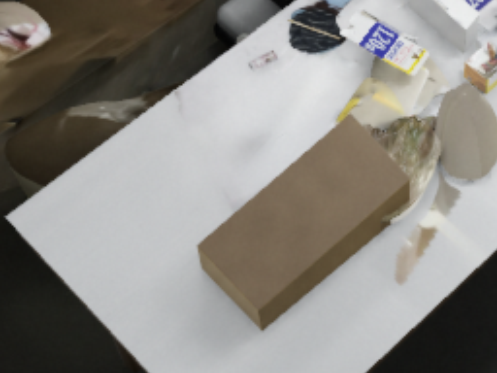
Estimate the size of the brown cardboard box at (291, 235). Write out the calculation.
Actual span: about 49.7 cm
Edges: (225, 293), (387, 153)
Apparent span = sqrt((387 - 225)^2 + (293 - 153)^2) = 214 px
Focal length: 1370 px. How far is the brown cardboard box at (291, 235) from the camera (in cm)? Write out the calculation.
Depth = focal length * actual span / apparent span = 1370 * 49.7 / 214 = 318.2 cm
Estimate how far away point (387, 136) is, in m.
3.39
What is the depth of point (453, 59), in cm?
356.7
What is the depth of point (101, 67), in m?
4.17
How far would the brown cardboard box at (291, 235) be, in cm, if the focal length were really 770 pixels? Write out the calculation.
Depth = focal length * actual span / apparent span = 770 * 49.7 / 214 = 178.8 cm
